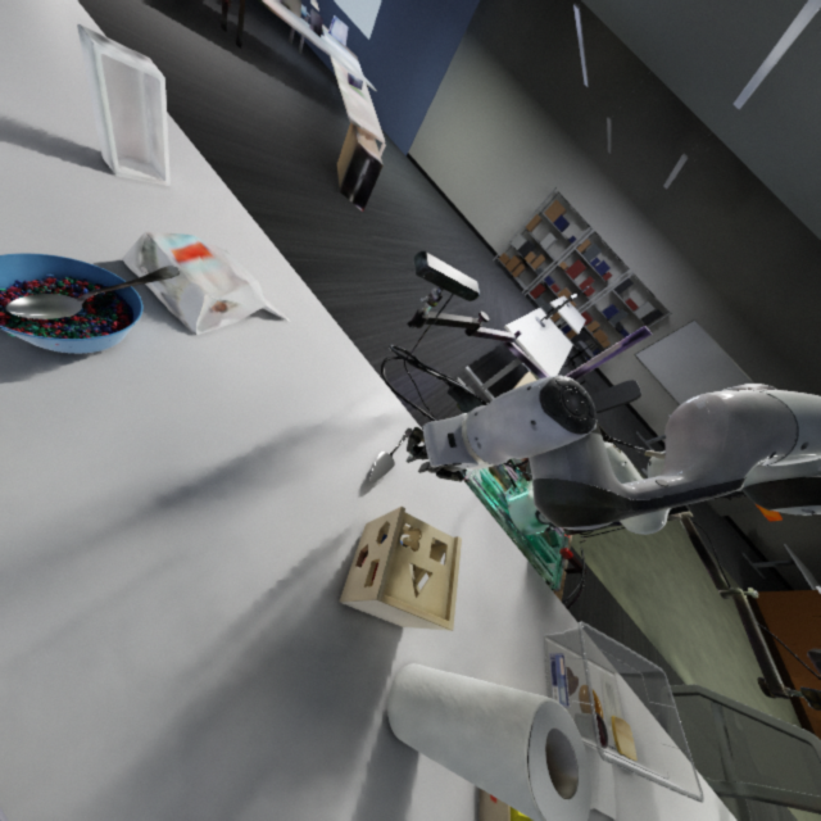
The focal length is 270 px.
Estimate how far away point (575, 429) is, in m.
0.278
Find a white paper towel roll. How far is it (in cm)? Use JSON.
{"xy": [518, 757], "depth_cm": 25.3}
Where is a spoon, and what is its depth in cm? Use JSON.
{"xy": [58, 307], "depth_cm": 41.7}
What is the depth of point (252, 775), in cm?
32.6
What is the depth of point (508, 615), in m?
0.642
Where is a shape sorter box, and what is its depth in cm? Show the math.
Location: (427, 543)
Edge pixels: (356, 551), (457, 585)
Span in the image = sqrt((457 - 356)^2 + (585 - 551)^2) = 107 px
Real span ≈ 19.1 cm
Distance = focal length * real span / span in the image = 270 * 19.1 / 107 = 48.2 cm
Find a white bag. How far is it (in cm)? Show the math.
Location: (203, 289)
Edge pixels: (175, 316), (233, 259)
Span in the image = sqrt((233 - 175)^2 + (316 - 259)^2) = 81 px
Real span ≈ 17.8 cm
Distance = focal length * real span / span in the image = 270 * 17.8 / 81 = 59.3 cm
